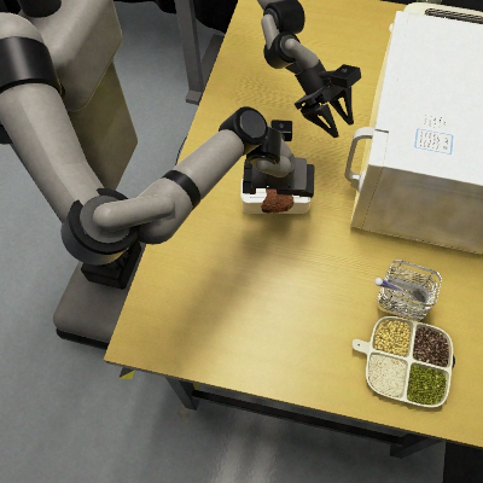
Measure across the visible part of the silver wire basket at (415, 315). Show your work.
Real size ≈ 11.1 cm
Endpoints: (402, 316), (417, 265)
Size in pixels = √((417 − 402)² + (316 − 265)²) = 53 px
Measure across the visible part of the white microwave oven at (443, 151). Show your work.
Real size ≈ 47.8 cm
Endpoints: (426, 242), (469, 23)
Size in pixels = √((469 − 426)² + (242 − 23)²) = 223 px
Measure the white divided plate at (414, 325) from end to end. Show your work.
Real size ≈ 19.5 cm
Endpoints: (352, 347), (451, 371)
Size in pixels = √((451 − 352)² + (371 − 347)²) = 102 px
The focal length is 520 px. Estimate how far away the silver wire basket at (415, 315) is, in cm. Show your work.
Depth = focal length × real size ÷ size in pixels = 520 × 11.1 ÷ 53 = 108.9 cm
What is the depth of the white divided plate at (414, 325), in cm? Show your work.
Depth = focal length × real size ÷ size in pixels = 520 × 19.5 ÷ 102 = 99.4 cm
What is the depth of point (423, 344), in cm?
104.2
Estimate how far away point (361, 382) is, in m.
1.020
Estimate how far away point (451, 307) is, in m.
1.096
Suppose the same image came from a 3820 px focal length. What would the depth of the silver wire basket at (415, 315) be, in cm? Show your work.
Depth = focal length × real size ÷ size in pixels = 3820 × 11.1 ÷ 53 = 800.0 cm
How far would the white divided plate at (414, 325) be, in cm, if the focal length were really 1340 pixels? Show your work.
Depth = focal length × real size ÷ size in pixels = 1340 × 19.5 ÷ 102 = 256.2 cm
